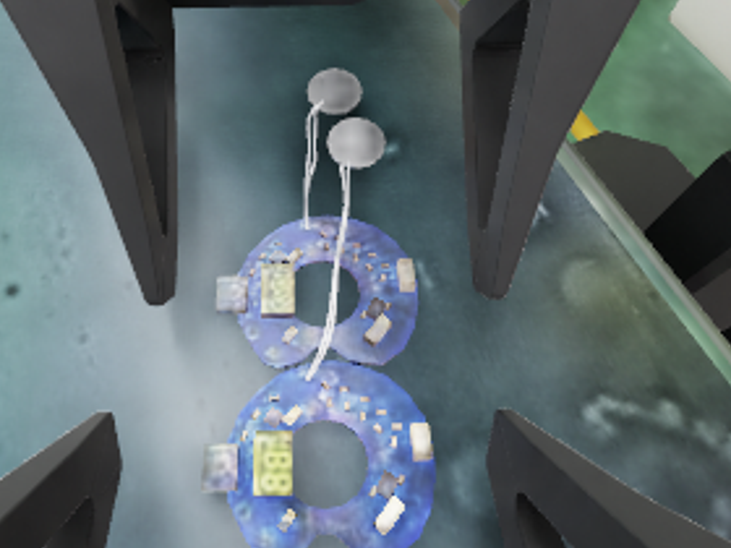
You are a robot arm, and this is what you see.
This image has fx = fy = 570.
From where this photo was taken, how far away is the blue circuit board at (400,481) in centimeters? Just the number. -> 13.3
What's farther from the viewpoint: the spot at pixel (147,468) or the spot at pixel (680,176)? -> spot at pixel (680,176)
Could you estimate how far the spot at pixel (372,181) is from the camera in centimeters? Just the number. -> 17.3
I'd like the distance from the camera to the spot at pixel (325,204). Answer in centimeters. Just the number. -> 16.7
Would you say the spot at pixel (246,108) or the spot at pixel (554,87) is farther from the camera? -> spot at pixel (246,108)
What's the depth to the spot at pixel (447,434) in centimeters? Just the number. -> 14.1
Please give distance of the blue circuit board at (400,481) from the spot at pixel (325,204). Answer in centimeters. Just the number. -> 7.9
